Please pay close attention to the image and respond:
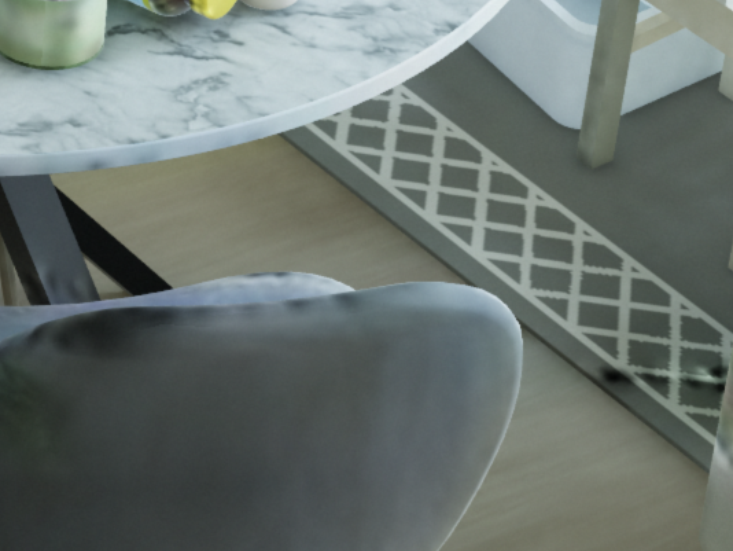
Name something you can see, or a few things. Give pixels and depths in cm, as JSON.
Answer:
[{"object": "chair", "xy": [126, 522], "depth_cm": 242.4}]

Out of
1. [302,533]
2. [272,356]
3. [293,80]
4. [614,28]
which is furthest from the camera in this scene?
[614,28]

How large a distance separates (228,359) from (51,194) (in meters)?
0.862

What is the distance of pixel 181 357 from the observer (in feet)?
7.570

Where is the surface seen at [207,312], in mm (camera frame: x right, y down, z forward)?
(-102, 24, 2303)

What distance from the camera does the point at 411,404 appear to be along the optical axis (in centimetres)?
241.9

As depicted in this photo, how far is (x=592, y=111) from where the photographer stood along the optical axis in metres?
3.862

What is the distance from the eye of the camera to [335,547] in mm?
2502

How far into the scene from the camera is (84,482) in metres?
2.392

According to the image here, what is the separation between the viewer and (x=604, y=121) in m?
3.866

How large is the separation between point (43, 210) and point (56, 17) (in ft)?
1.888

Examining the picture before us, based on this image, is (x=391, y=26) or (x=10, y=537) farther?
(x=391, y=26)

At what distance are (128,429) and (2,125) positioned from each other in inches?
11.79

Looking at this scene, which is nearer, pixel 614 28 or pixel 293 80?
pixel 293 80

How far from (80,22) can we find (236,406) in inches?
14.87

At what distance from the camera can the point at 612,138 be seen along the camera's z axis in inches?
153.29

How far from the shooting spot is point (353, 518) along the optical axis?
248.4 centimetres

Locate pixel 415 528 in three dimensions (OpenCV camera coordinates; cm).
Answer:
(3.4, 17.8, 253.3)
